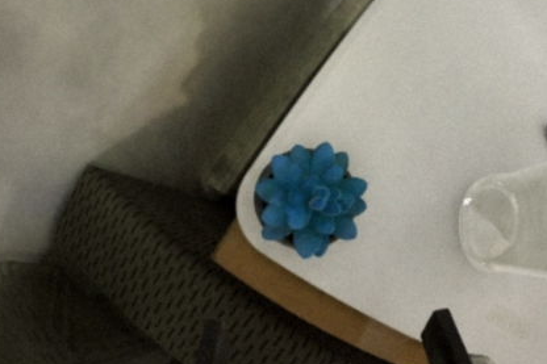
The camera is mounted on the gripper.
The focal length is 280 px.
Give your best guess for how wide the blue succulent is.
It's about 5.9 cm across.

